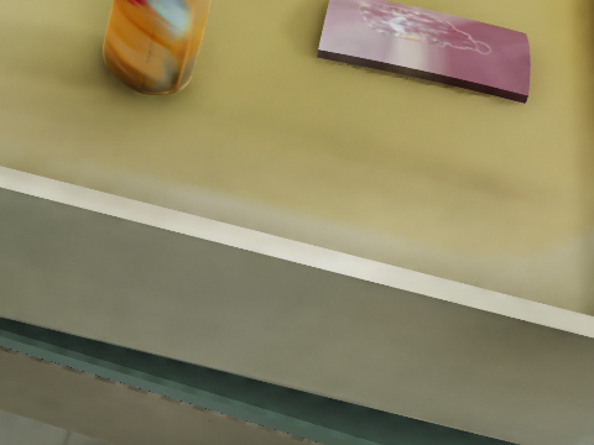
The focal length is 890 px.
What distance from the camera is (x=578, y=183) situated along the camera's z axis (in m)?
0.243

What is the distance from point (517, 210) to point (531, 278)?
0.074 ft

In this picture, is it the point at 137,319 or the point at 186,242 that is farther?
the point at 137,319

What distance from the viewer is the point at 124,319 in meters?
0.235

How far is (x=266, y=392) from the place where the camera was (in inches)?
10.18

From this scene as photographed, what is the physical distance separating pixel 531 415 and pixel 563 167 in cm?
6.9

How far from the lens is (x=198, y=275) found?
0.701ft

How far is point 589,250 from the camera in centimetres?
22.7

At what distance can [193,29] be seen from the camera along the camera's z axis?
22.6 centimetres

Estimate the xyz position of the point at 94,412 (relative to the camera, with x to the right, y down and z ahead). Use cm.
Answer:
(-6.3, 6.0, 28.4)

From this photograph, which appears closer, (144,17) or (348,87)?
(144,17)

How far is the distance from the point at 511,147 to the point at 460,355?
0.216 ft

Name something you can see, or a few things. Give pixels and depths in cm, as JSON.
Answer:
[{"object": "pink rectangular slab", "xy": [405, 35], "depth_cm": 26.6}, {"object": "small orange bottle", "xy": [147, 20], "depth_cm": 22.2}]

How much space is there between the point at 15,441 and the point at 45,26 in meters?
0.943

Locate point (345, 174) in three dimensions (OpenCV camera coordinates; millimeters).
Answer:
(13, -13, 232)

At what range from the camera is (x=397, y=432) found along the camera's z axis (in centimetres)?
25.6

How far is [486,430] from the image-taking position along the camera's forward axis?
241 mm

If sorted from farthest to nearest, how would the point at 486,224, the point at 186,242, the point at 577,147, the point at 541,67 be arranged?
the point at 541,67
the point at 577,147
the point at 486,224
the point at 186,242
